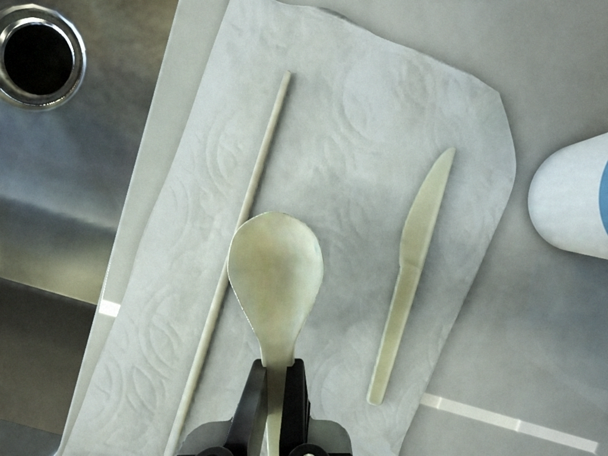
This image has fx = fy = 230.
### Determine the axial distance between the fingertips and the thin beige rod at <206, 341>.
0.028 meters

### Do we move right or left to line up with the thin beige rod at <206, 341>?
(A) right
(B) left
(B)

